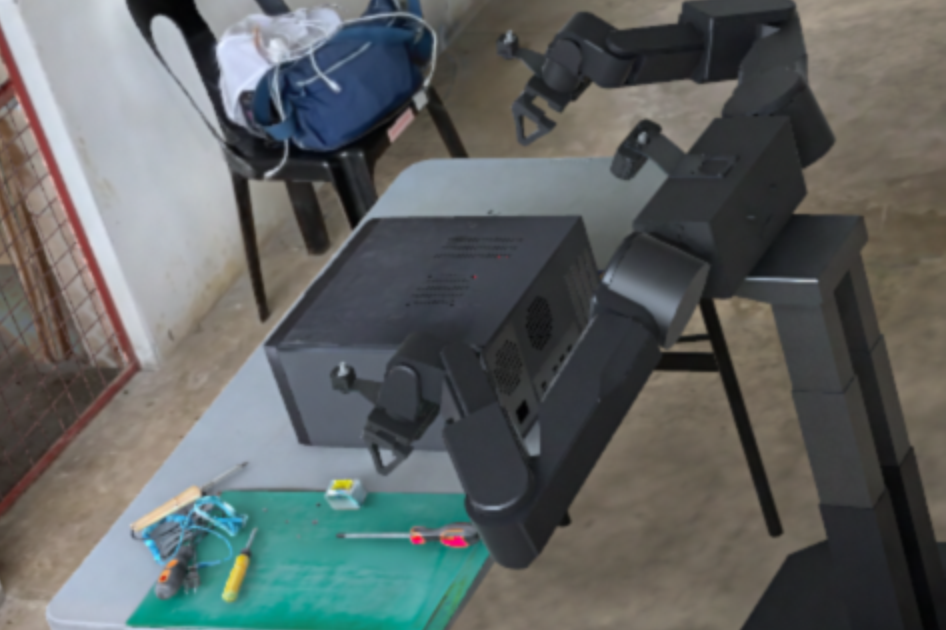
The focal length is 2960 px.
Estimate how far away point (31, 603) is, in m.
5.470
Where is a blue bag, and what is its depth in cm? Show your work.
Location: (371, 85)
Endpoints: (320, 46), (369, 131)
Size in pixels = sqrt((369 - 320)**2 + (131 - 46)**2) = 98 px
Real size ~ 19.1 cm
Distance from the camera = focal length * real size / size in pixels = 2960 * 19.1 / 98 = 576.9 cm
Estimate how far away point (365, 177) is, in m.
5.680
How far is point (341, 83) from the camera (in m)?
5.674
